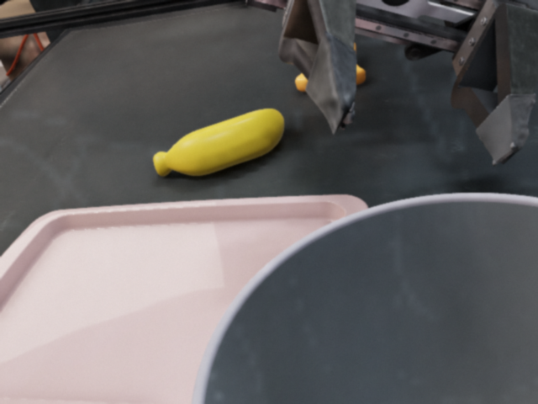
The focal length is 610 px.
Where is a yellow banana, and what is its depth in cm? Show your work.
Pixel: (248, 146)
Endpoints: (155, 168), (284, 124)
Size in pixels = √((284 − 155)² + (168 − 124)²) = 136 px
True size ≈ 9.3 cm
Depth = focal length × true size ÷ size in pixels = 610 × 9.3 ÷ 136 = 41.7 cm
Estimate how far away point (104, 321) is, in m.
0.316
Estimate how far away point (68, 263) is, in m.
0.363
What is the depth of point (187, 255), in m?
0.346
